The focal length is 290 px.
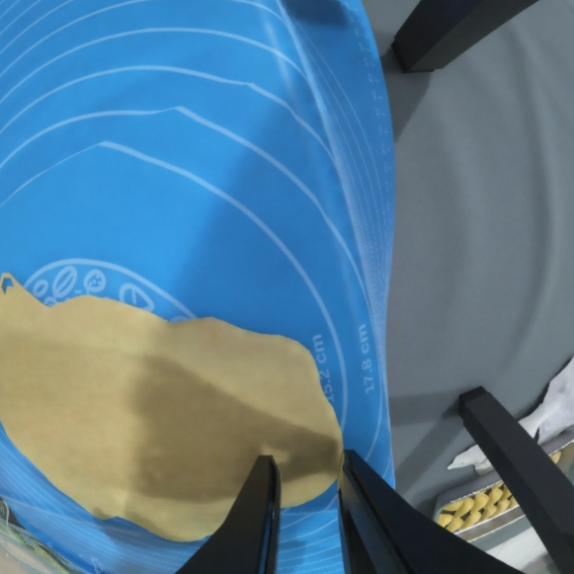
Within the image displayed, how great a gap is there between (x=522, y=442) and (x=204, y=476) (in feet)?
1.11

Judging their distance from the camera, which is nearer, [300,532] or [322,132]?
[322,132]

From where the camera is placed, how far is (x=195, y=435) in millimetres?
80

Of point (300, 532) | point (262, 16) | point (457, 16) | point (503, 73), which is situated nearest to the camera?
point (262, 16)

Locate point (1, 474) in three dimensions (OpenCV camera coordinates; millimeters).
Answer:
(-192, 126, 100)

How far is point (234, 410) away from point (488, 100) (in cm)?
38.9

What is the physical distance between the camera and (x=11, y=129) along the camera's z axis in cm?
5.5

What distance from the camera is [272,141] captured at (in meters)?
0.06

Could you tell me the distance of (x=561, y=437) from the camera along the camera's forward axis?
36.2 centimetres

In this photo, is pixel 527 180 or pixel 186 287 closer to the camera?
pixel 186 287

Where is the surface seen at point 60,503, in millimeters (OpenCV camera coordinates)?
(-132, 126, 102)

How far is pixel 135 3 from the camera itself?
1.88 inches

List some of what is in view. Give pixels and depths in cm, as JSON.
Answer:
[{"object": "steel baking tray", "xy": [488, 479], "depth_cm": 36.9}, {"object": "flattened dough sheet", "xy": [177, 426], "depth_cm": 7.9}, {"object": "white sheet", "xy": [563, 399], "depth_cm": 32.6}]

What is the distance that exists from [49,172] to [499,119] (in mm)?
401

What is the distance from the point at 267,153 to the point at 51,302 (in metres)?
0.08

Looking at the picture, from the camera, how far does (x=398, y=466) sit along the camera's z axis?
1.237 feet

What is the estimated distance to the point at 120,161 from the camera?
0.06 meters

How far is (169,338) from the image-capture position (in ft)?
0.23
